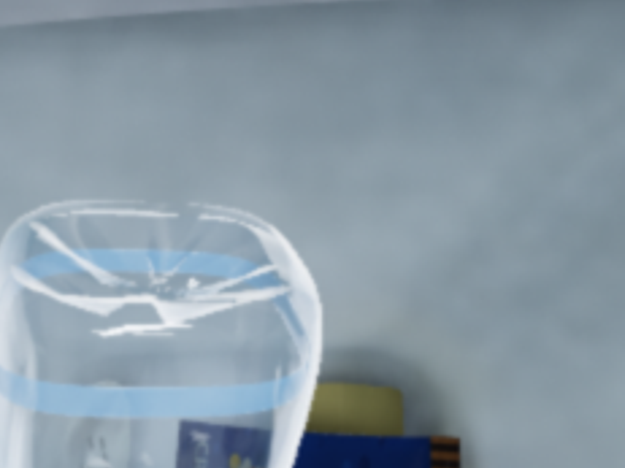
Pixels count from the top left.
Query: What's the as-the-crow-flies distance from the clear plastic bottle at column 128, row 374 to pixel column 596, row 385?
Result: 11.8 centimeters.
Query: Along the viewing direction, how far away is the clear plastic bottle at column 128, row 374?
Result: 7.8 centimeters.
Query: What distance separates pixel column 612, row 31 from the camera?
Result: 9.1 centimeters.
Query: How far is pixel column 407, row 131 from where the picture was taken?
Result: 10.7 centimeters.
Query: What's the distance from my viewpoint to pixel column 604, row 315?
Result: 14.8 centimeters.
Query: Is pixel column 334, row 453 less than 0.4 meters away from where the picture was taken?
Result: Yes.
